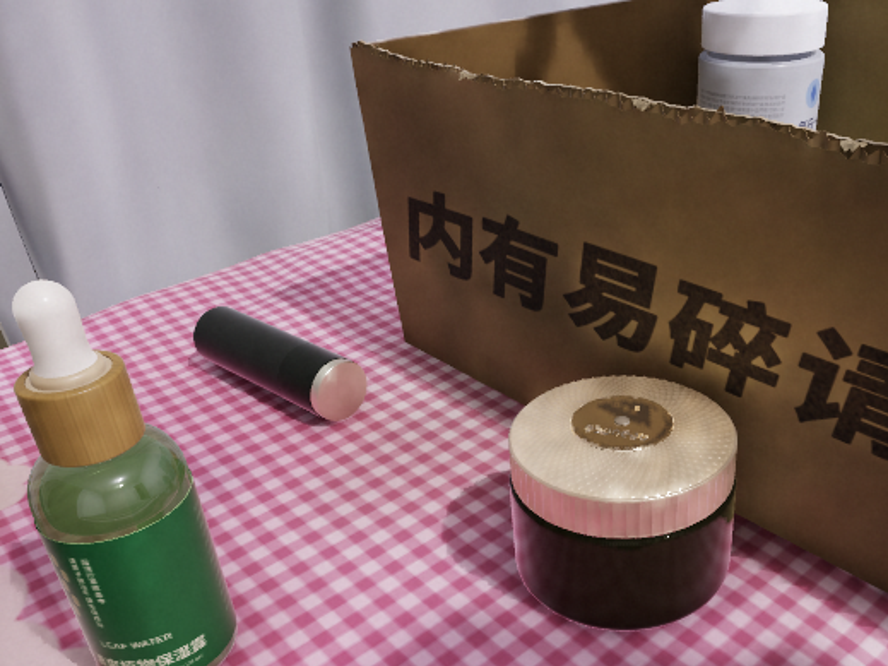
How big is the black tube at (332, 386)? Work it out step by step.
True size ≈ 2.9 cm
Endpoints: (282, 361), (362, 401)
Size in pixels = √((362 - 282)² + (401 - 361)²) = 89 px
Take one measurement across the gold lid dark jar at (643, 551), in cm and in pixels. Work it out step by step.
True size ≈ 5.1 cm
Endpoints: (515, 550), (730, 552)
Size in pixels = √((730 - 515)² + (552 - 550)²) = 215 px
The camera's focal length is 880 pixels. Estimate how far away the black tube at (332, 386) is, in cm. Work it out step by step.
Distance = focal length · true size / size in pixels = 880 · 2.9 / 89 = 28.7 cm
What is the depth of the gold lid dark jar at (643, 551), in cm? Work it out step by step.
Distance = focal length · true size / size in pixels = 880 · 5.1 / 215 = 20.9 cm
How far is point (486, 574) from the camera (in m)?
0.226
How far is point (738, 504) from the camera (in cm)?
24.0
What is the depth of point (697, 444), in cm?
19.9
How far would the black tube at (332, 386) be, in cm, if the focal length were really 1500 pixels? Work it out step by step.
Distance = focal length · true size / size in pixels = 1500 · 2.9 / 89 = 48.9 cm
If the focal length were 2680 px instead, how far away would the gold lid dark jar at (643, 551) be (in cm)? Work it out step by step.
Distance = focal length · true size / size in pixels = 2680 · 5.1 / 215 = 63.6 cm
